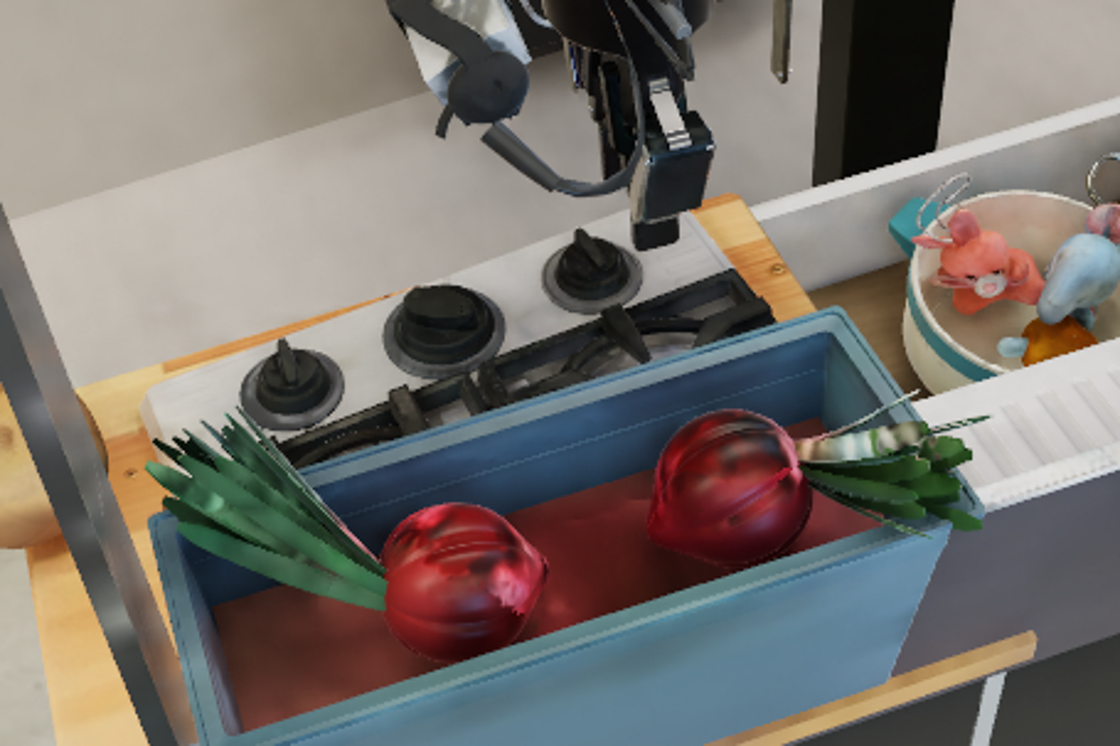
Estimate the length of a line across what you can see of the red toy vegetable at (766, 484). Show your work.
Physical size ≈ 10.2 cm
Opposite edges: (652, 496), (957, 466)
Size in pixels = sqrt((957 - 652)^2 + (496 - 466)^2) = 306 px
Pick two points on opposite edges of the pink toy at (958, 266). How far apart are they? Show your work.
Physical size ≈ 4.5 cm
Opposite edges: (933, 285), (1001, 235)
Size in pixels = sqrt((1001 - 933)^2 + (285 - 235)^2) = 84 px
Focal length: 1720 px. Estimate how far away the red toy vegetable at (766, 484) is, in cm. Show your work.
Distance from the camera = focal length * physical size / size in pixels = 1720 * 10.2 / 306 = 57.3 cm
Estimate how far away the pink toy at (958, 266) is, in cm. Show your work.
Distance from the camera = focal length * physical size / size in pixels = 1720 * 4.5 / 84 = 92.1 cm
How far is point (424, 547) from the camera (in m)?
0.563
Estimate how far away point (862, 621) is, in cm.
59.4
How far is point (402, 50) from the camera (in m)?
1.958
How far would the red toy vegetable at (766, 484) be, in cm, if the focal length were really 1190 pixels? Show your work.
Distance from the camera = focal length * physical size / size in pixels = 1190 * 10.2 / 306 = 39.7 cm
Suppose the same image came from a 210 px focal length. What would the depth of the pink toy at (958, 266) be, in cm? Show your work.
Distance from the camera = focal length * physical size / size in pixels = 210 * 4.5 / 84 = 11.2 cm
